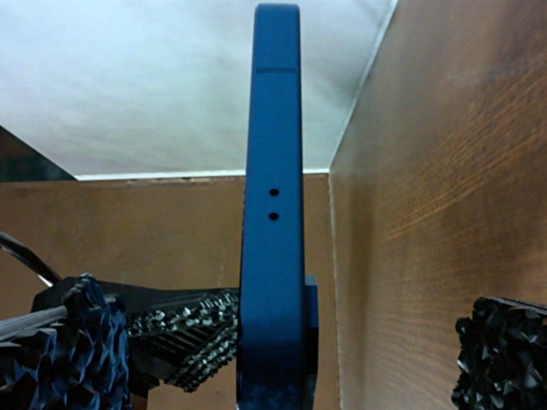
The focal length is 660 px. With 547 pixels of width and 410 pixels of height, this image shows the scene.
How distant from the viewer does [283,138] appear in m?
0.092

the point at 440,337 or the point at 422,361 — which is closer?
the point at 440,337

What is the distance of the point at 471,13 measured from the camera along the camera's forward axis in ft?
0.908

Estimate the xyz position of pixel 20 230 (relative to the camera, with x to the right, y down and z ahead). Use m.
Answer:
(-0.350, 0.035, 0.908)

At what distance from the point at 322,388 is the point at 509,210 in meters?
0.661

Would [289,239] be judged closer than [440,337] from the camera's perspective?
Yes

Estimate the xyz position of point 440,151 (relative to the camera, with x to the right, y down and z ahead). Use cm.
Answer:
(8.4, -2.7, 33.3)

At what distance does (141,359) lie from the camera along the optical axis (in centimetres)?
23.8

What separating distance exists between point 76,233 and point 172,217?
13.4 centimetres

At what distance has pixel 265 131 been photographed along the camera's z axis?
93mm

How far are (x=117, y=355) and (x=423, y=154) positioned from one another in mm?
302

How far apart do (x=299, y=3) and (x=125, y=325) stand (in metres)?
0.366

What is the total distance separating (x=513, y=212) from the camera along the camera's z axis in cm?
23.6

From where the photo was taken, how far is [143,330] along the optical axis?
21.7 centimetres

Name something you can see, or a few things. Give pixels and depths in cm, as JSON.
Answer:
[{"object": "phone", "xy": [275, 343], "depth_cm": 7.3}]

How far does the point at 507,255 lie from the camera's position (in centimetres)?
24.4

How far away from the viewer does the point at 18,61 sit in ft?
1.671

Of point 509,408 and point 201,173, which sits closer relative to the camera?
point 509,408
